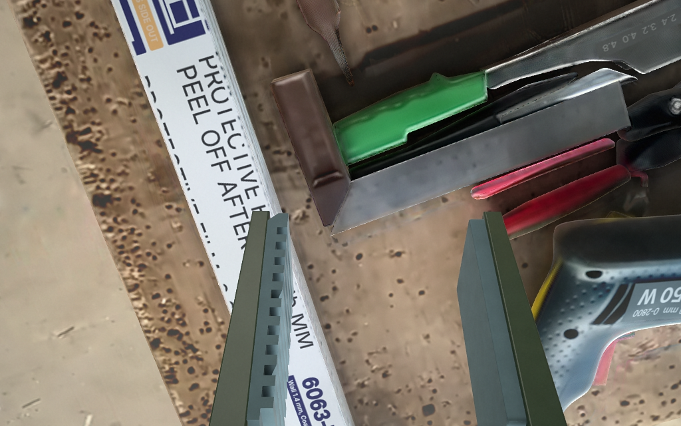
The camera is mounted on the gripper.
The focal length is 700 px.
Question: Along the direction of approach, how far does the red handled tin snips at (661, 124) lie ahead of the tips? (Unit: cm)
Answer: 25.7 cm ahead.

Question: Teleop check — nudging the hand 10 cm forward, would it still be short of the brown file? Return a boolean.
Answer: True

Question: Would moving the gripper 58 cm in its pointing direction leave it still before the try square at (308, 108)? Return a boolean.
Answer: False

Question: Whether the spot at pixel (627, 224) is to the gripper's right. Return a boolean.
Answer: True

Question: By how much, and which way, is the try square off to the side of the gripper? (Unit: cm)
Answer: From here, 2.7 cm left.

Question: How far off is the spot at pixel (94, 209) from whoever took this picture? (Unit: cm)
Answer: 47.4 cm, roughly.

